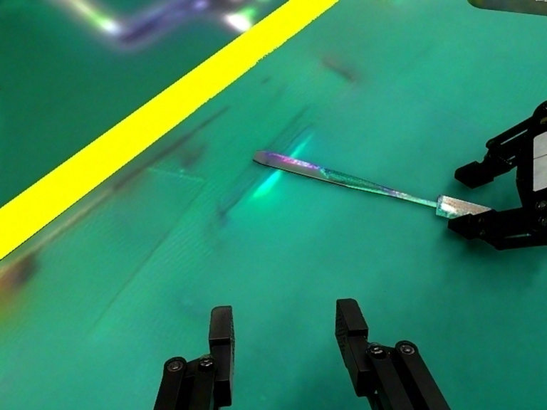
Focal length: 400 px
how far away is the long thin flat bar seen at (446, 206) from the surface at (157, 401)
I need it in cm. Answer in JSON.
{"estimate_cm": 24.4}
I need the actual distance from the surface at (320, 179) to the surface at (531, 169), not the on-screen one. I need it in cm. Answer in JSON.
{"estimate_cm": 13.6}
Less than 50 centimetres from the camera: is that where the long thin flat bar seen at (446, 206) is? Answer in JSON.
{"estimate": true}
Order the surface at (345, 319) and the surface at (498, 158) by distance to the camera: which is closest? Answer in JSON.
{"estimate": "surface at (345, 319)"}
